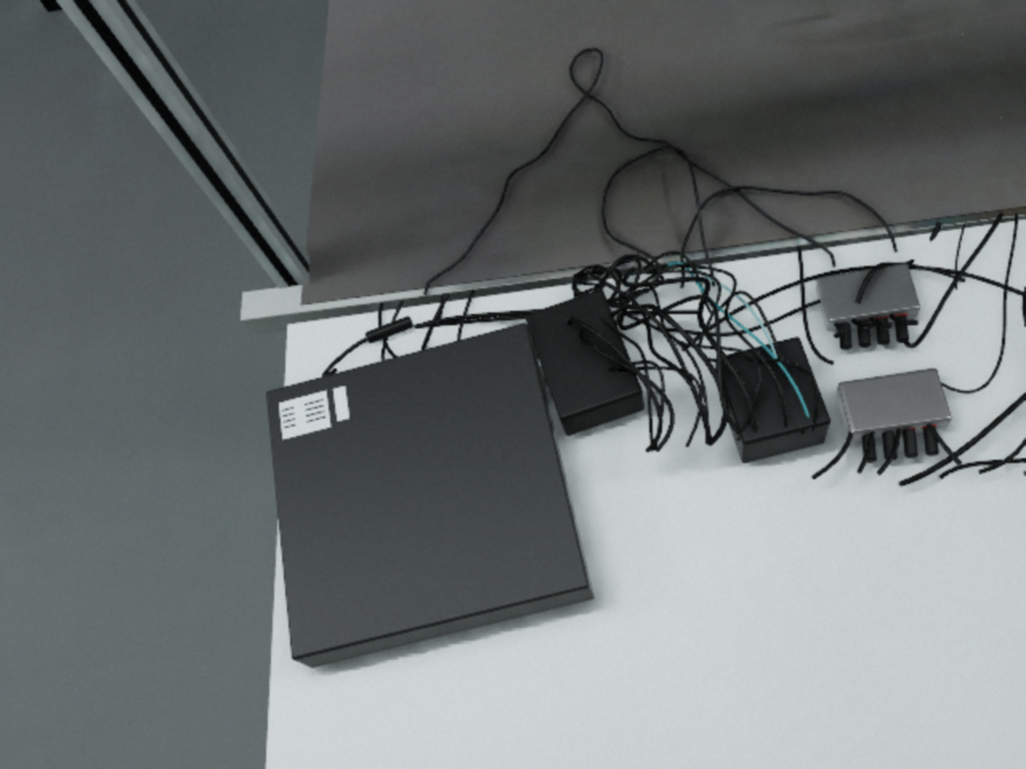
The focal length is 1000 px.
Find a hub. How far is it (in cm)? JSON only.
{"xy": [885, 292], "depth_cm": 105.8}
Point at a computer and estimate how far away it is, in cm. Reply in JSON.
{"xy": [407, 539], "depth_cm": 100.5}
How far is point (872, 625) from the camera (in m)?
0.945
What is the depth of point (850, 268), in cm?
109.8
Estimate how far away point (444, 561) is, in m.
0.988
